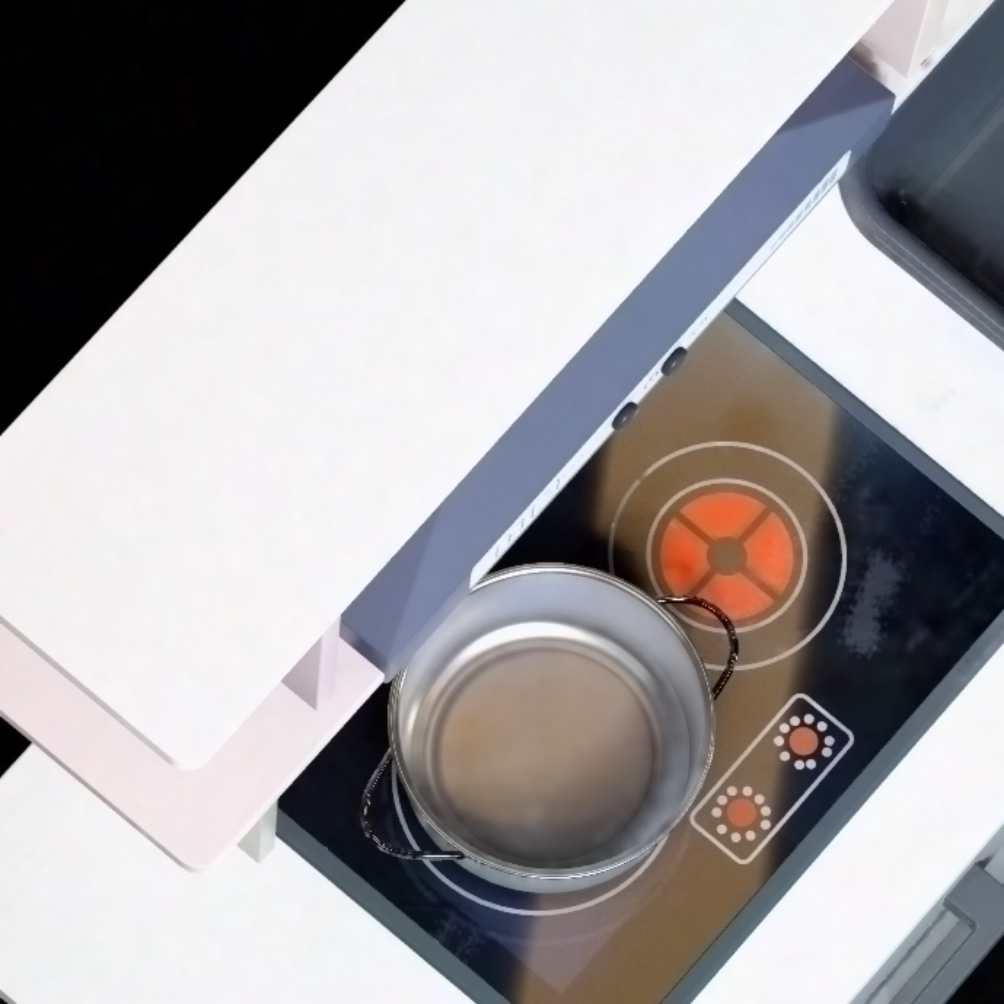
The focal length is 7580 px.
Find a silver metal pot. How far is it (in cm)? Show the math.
Location: (529, 754)
Endpoints: (506, 887), (593, 568)
Span in the image = √((593 − 506)² + (887 − 568)²) = 331 px
Actual span ≈ 12.3 cm
Depth = focal length × actual span / span in the image = 7580 × 12.3 / 331 = 281.7 cm
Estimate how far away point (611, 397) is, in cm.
260.3
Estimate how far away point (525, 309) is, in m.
2.491
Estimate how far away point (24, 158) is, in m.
3.490
